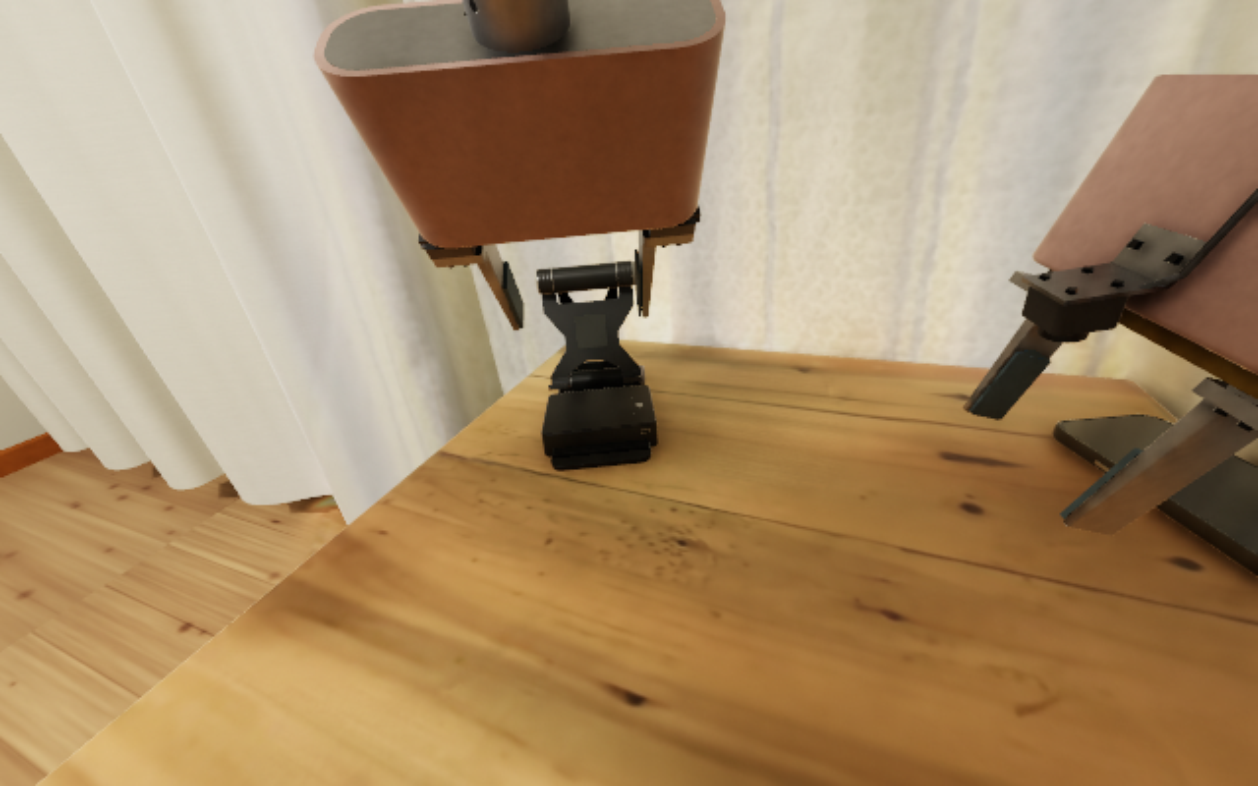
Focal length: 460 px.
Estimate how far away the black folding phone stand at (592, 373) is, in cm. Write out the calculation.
Actual size ≈ 16.9 cm
Endpoints: (582, 265), (602, 467)
Apparent size = sqrt((602 - 582)^2 + (467 - 265)^2) = 203 px
Depth = focal length * actual size / apparent size = 460 * 16.9 / 203 = 38.3 cm
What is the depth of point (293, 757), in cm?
20.1
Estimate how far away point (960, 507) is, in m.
0.296
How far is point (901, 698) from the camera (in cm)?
20.2
